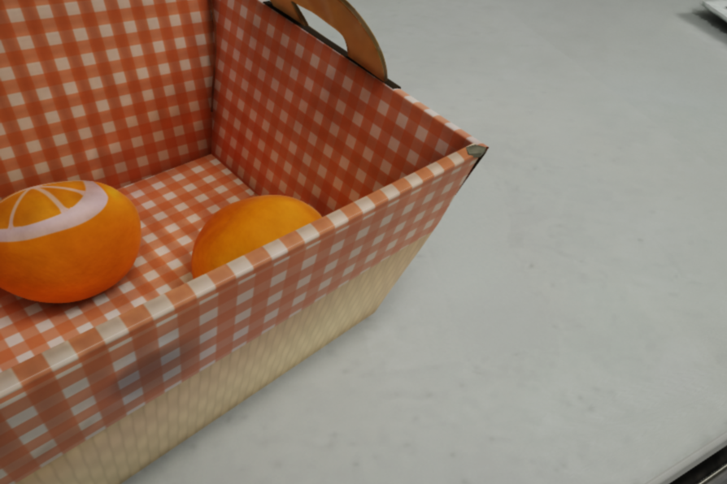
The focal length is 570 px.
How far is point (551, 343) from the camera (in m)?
0.269
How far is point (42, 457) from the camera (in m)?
0.135
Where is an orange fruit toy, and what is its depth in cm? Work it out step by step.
Pixel: (63, 258)
Edge pixels: (70, 181), (70, 302)
Apparent size = 302 − 181 = 121 px
Physical size ≈ 4.6 cm
Depth = focal length × physical size / apparent size = 570 × 4.6 / 121 = 21.7 cm
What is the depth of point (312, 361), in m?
0.238
